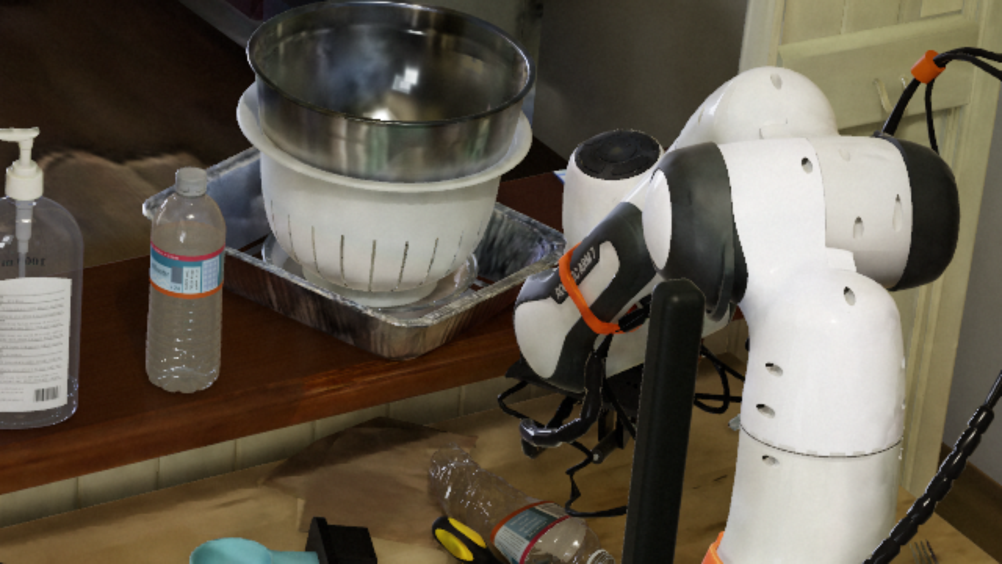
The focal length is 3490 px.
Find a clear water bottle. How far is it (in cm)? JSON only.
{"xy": [190, 296], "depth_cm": 294.8}
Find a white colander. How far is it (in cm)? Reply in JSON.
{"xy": [354, 242], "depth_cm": 306.8}
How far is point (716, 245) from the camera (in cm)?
233.2
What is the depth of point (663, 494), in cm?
202.3
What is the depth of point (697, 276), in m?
2.343
